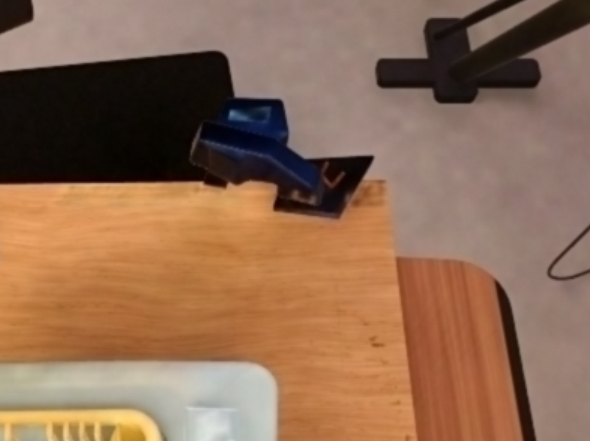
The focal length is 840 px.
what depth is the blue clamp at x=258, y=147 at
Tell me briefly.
It's roughly 557 millimetres from the lens.
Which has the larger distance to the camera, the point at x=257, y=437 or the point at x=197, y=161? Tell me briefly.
The point at x=197, y=161, it's more distant.
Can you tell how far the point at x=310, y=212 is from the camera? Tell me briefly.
I'd estimate 614 millimetres.
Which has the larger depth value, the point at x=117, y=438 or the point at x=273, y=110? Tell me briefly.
The point at x=273, y=110, by depth.
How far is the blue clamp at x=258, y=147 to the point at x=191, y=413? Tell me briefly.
Roughly 188 millimetres in a straight line.
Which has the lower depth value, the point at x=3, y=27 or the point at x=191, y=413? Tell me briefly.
Should be the point at x=3, y=27.
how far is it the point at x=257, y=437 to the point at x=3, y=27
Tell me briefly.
I'd say 252 millimetres.
